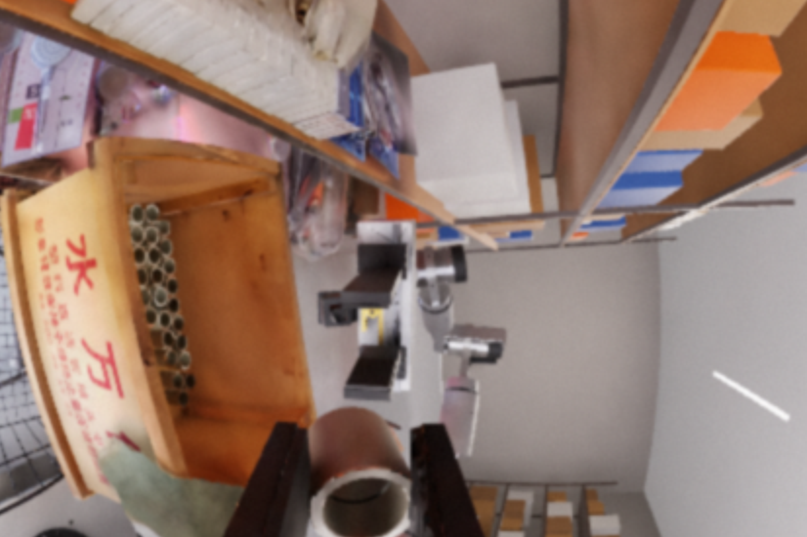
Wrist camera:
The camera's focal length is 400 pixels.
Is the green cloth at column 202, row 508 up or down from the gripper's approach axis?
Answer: Shift down.
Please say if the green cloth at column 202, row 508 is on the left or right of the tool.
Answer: Easy: left.
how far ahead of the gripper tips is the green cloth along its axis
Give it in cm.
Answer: Approximately 16.3 cm.
